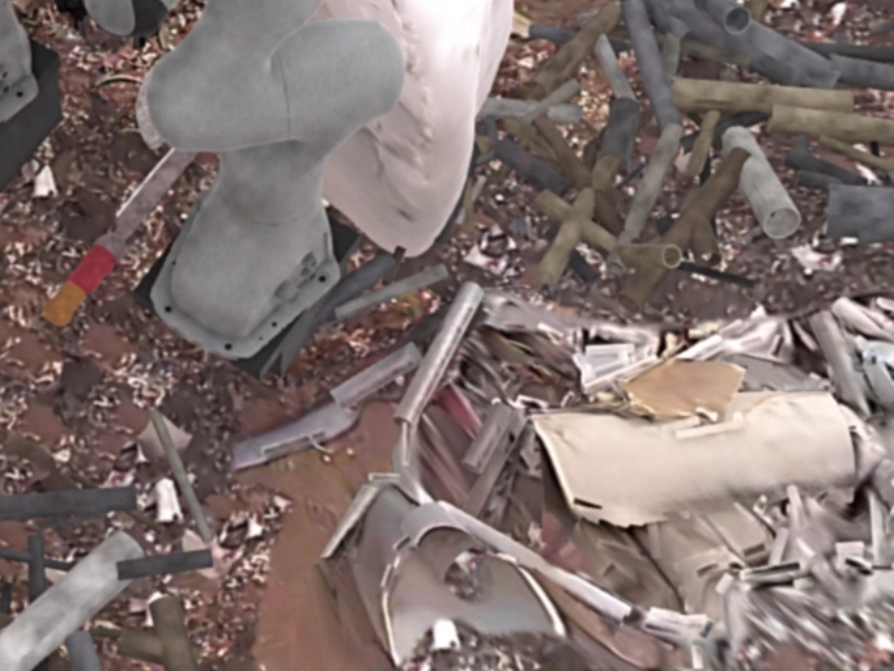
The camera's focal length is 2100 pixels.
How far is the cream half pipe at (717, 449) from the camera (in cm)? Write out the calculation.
Physical size ≈ 33.8 cm
Opposite edges: (541, 474), (849, 432)
Size in the image = √((849 - 541)² + (474 - 432)²) = 311 px
Distance = focal length · physical size / size in the image = 2100 · 33.8 / 311 = 228.2 cm
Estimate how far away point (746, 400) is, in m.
2.332
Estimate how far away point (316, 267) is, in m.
2.330
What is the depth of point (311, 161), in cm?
210.6
